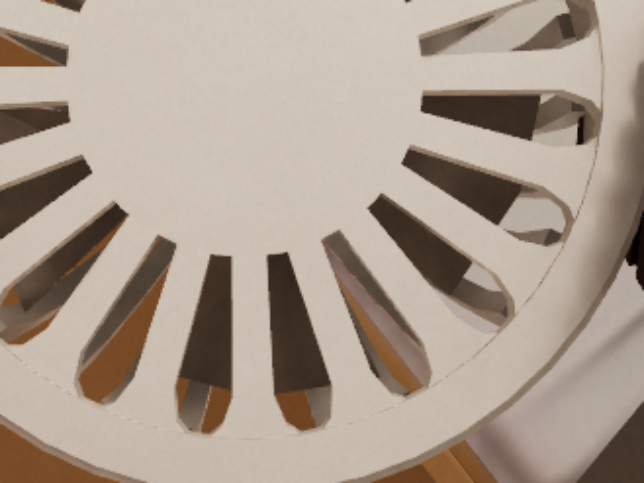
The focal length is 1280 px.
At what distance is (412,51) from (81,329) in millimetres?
30

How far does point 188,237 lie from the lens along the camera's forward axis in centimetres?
8.9

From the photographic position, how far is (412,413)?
89 millimetres

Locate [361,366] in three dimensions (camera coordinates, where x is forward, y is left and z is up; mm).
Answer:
(90, -3, -9)

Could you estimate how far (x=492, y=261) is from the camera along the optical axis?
9.0cm

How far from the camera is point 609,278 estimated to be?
0.091 metres

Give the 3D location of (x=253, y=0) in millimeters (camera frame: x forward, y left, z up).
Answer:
(90, 5, 17)

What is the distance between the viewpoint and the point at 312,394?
0.400 feet

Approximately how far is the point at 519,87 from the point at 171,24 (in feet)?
0.082

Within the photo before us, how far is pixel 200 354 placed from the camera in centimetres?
11.3

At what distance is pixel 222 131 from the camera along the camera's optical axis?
0.089 meters

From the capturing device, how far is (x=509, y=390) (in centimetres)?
9.0

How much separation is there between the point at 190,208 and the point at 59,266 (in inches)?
0.69

